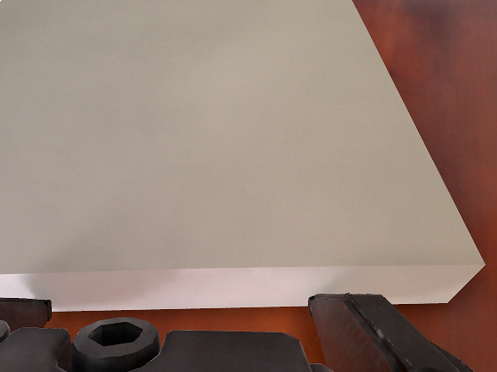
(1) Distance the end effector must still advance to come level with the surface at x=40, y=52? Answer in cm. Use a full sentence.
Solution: The approach depth from the fingertips to the surface at x=40, y=52 is about 5.9 cm.
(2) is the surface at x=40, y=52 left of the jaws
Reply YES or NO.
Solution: YES
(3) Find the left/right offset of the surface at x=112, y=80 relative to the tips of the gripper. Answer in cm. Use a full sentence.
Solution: Measured left/right from the fingertips, the surface at x=112, y=80 sits 2.8 cm left.
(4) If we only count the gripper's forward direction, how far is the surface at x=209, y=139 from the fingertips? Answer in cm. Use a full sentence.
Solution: For the fingertips to be even with the surface at x=209, y=139, the arm must advance 2.3 cm.
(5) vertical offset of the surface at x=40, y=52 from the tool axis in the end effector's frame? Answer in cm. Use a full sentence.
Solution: The up/down offset of the surface at x=40, y=52 from the tool axis, in the end effector's frame, is 7.7 cm up.
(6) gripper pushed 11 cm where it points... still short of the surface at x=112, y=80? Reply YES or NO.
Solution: NO
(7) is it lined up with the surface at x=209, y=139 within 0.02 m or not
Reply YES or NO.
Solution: NO
